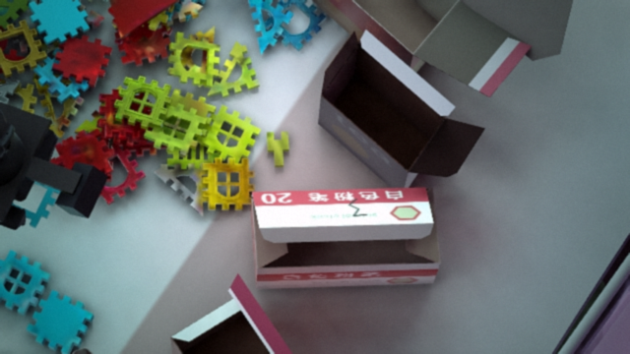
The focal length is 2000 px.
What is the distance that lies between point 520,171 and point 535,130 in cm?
4.7

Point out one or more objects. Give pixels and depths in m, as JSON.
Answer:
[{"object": "lime green window tile", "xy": [163, 99], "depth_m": 1.961}, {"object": "solid blue tile", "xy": [55, 16], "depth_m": 1.989}]

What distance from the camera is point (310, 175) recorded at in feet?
6.479

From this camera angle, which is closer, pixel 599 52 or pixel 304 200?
pixel 304 200

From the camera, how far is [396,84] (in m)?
1.939

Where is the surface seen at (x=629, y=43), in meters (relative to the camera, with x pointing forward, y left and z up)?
(2.035, -0.320, 0.136)

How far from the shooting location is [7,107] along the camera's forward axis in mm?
1804

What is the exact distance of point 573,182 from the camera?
1.985 metres

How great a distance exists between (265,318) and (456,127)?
0.927 ft

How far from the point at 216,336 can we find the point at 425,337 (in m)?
0.202

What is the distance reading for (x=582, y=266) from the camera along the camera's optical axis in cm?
195.7

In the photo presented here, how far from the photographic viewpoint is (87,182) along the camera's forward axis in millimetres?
1751

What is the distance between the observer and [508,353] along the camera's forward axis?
192.6 centimetres

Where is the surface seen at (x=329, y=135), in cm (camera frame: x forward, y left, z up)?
(198.9, -1.4, 4.2)

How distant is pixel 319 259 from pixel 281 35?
0.781ft

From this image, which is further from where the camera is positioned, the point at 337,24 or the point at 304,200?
the point at 337,24

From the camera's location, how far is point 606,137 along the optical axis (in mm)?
2002
